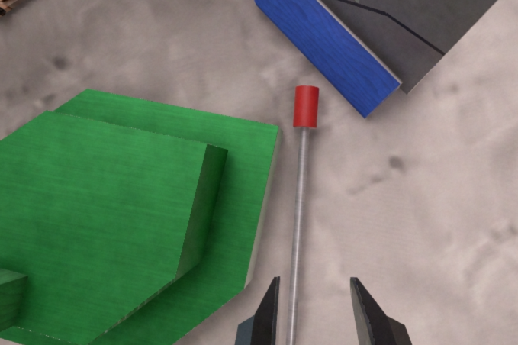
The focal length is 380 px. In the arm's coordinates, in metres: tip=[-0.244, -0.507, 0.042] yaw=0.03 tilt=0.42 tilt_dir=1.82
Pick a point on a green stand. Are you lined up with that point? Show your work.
Green stand: pixel (136, 271)
Spot straight below the gripper: (320, 247)
Offset right in the image ≈ -0.086 m
Offset up in the image ≈ -0.002 m
Image right, in the arm's axes = (cos(yaw), sin(yaw)) = (cos(0.03), sin(0.03)) = (1.000, 0.030)
Image up, in the arm's axes = (-sin(yaw), cos(yaw)) = (-0.030, 1.000)
Move = offset right × image right + offset up × image up = -0.086 × (1.000, 0.030) + (-0.002) × (-0.030, 1.000) = (-0.086, -0.005) m
New position = tip + move = (-0.244, -0.507) + (-0.086, -0.005) = (-0.330, -0.512) m
Distance to move = √((-0.086)² + (-0.005)²) = 0.086 m
Lined up (within 0.02 m)? 0.086 ≥ 0.02, so no
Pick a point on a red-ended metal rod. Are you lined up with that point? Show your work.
Red-ended metal rod: pixel (308, 100)
Spot straight below the gripper: (320, 247)
Offset right in the image ≈ -0.006 m
Offset up in the image ≈ 0.090 m
Image right, in the arm's axes = (cos(yaw), sin(yaw)) = (cos(0.03), sin(0.03)) = (1.000, 0.030)
Image up, in the arm's axes = (-sin(yaw), cos(yaw)) = (-0.030, 1.000)
Move = offset right × image right + offset up × image up = -0.006 × (1.000, 0.030) + 0.090 × (-0.030, 1.000) = (-0.009, 0.090) m
New position = tip + move = (-0.244, -0.507) + (-0.009, 0.090) = (-0.253, -0.417) m
Distance to move = √((-0.009)² + 0.090²) = 0.090 m
Lined up (within 0.02 m)? 0.090 ≥ 0.02, so no
